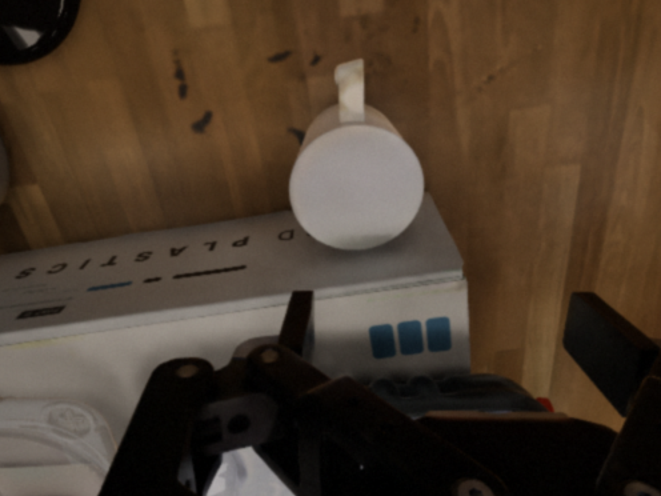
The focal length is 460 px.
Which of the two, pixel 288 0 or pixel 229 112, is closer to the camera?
pixel 288 0

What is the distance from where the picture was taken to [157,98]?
301 mm

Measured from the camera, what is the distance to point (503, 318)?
389 millimetres

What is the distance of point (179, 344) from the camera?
0.840 feet

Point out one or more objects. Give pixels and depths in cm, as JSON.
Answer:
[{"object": "white mug", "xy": [372, 176], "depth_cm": 24.1}]

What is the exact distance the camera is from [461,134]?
0.314 meters

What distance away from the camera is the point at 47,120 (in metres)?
0.308

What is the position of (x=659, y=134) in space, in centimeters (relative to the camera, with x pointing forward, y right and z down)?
(31.4, 23.0, -8.0)

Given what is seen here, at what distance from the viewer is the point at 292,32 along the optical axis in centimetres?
28.3

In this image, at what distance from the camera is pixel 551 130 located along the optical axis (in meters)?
0.313

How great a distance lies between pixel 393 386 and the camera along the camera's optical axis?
0.242 meters

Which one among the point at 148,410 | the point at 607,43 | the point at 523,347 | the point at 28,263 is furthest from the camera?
the point at 523,347

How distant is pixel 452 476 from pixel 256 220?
27.7cm

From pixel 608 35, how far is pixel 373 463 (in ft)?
1.039

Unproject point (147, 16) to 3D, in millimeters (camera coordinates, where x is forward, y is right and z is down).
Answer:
(279, -111, -141)

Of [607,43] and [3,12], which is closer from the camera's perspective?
[3,12]

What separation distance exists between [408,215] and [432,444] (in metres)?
0.184

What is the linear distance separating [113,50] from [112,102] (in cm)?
3.3
